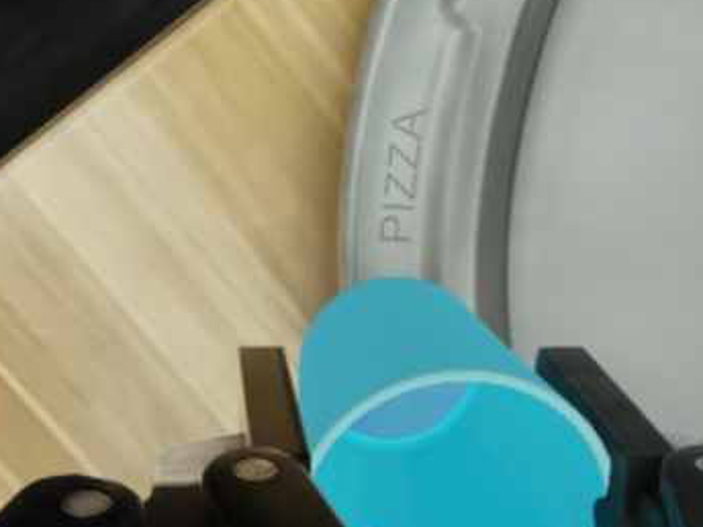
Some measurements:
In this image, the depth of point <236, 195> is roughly 21 cm.
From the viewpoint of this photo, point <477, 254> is 20 cm away.
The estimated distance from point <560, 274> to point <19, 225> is 10 cm.
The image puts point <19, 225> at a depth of 20 cm.
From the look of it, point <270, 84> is 20 cm from the camera.
